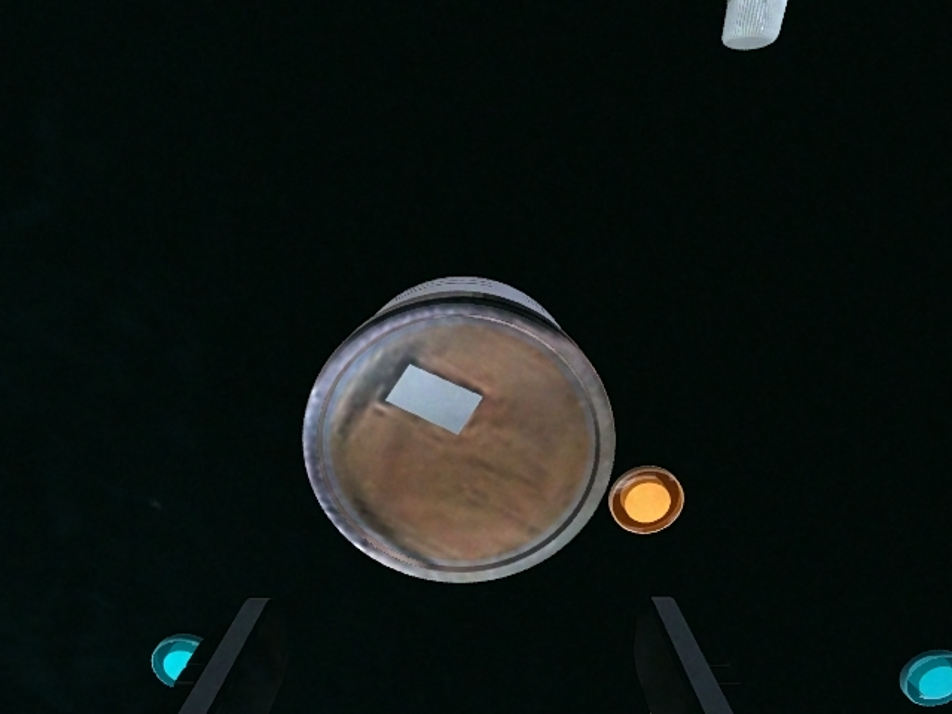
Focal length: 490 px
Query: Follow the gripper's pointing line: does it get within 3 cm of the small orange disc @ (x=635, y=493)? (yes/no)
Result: no
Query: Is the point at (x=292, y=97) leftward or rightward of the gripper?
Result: left
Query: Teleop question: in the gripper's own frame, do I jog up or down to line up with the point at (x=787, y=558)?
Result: down
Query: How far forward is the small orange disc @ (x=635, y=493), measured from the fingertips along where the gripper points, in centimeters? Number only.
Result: 7.0
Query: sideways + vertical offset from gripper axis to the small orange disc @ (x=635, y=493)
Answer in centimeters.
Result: right: 6.7, down: 1.0
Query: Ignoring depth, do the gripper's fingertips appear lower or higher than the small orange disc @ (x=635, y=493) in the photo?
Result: lower
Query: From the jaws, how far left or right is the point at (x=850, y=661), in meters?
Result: right: 0.176
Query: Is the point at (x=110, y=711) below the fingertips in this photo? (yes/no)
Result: yes
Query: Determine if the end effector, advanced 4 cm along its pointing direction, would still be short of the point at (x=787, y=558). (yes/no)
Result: yes
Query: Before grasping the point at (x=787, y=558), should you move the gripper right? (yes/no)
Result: yes
